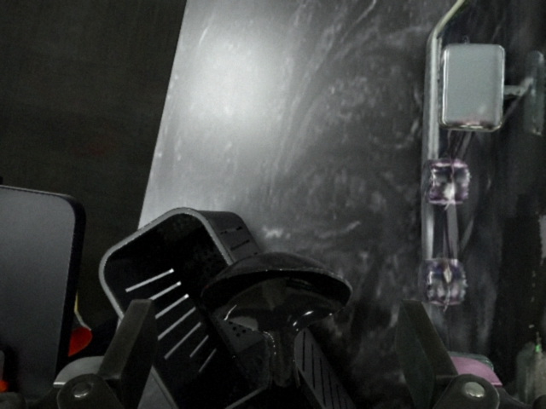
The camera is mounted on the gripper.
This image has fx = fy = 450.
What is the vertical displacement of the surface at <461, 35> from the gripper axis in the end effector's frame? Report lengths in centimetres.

8.9 cm up

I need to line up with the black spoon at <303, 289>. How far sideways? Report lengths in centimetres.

1.2 cm right

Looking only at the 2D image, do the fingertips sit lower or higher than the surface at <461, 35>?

Lower

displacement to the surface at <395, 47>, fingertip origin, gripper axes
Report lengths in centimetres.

8.3 cm right, 7.8 cm up and 18.3 cm forward

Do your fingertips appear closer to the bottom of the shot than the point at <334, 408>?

Nope

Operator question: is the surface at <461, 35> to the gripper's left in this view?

Nope

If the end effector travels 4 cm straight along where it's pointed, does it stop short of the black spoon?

Nope

